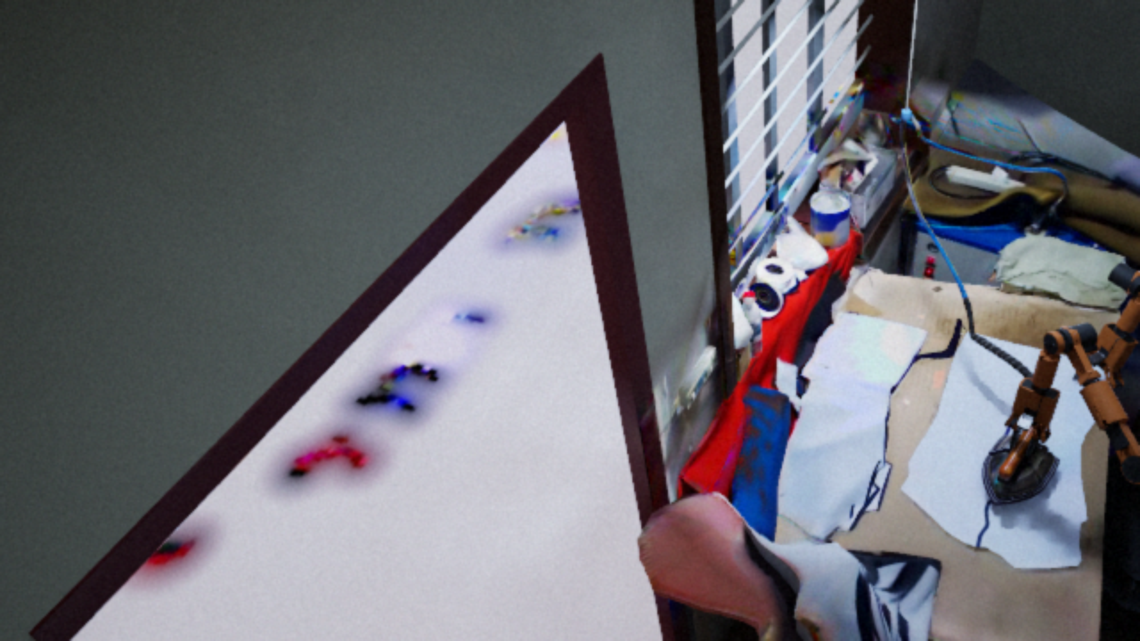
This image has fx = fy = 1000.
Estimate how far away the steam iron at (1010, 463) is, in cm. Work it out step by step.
Actual size ~ 15.1 cm
Edge pixels: (995, 445), (1036, 494)
Apparent size = sqrt((1036 - 995)**2 + (494 - 445)**2) = 64 px
Depth = focal length * actual size / apparent size = 1000 * 15.1 / 64 = 235.9 cm
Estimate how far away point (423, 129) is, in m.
1.284
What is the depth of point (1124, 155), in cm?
315.7
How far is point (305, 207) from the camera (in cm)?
114.5
